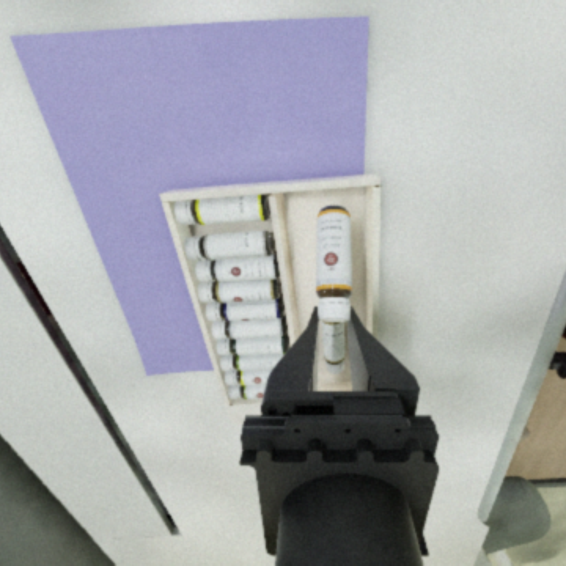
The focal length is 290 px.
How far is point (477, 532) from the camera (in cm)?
57.0
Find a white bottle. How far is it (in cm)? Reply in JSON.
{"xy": [330, 351], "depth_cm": 31.8}
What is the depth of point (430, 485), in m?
0.121
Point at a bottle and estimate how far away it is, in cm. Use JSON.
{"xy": [330, 274], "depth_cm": 18.7}
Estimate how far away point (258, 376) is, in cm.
33.5
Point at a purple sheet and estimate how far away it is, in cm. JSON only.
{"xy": [304, 90], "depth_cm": 22.7}
